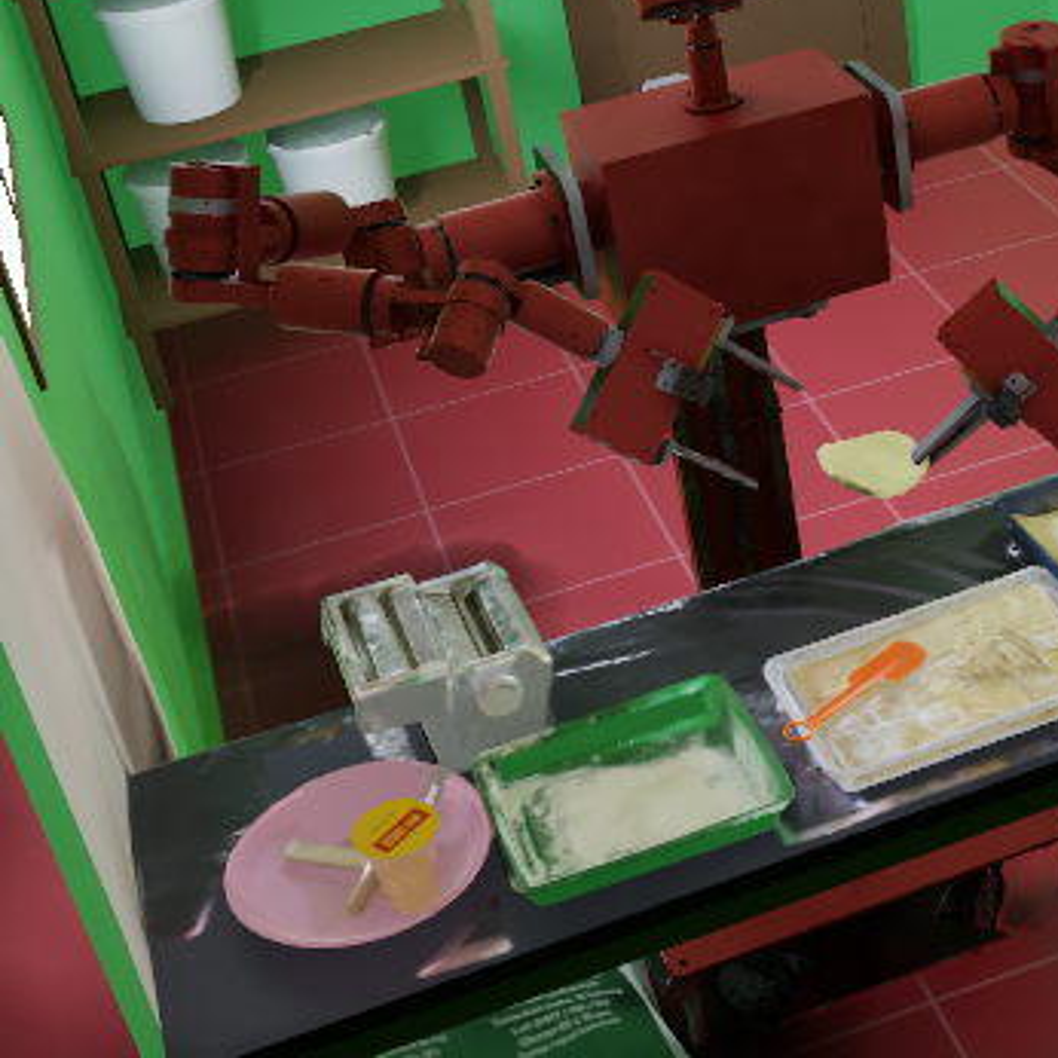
Teleop here, how wide is the green flour tray at 692,772 so I can set the jaws (meters)? 0.26 m
